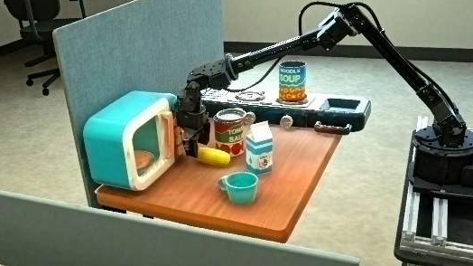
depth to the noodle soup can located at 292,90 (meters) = 1.15
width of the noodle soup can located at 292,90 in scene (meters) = 0.06
